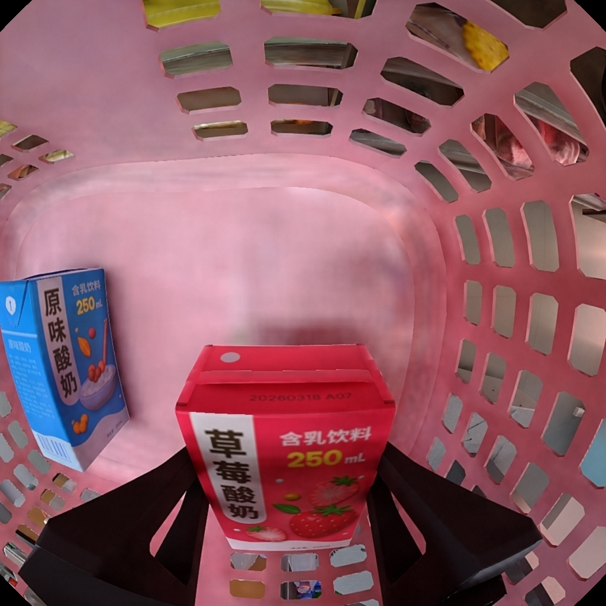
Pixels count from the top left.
Question: Work out which of the point at (467, 353) and the point at (337, 129) is closer to the camera.
Answer: Going with the point at (337, 129).

Question: How far does the camera sit from the red drink carton near (241, 415)? A rough figure will do.
Answer: The depth is 7 cm.

Question: Estimate the camera's range to the blue drink carton near (53, 396). A rough figure will do.
Answer: Close to 9 cm.

